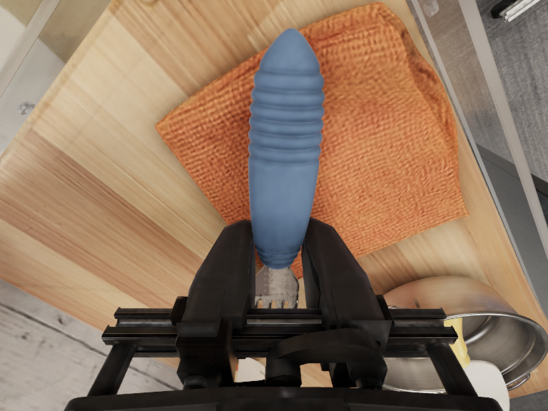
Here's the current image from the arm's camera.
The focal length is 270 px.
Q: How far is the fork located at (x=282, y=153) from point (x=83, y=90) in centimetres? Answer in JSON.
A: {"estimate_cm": 8.3}
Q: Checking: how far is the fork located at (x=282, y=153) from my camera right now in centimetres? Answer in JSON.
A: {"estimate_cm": 7.9}
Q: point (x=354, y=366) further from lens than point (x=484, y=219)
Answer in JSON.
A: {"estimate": false}
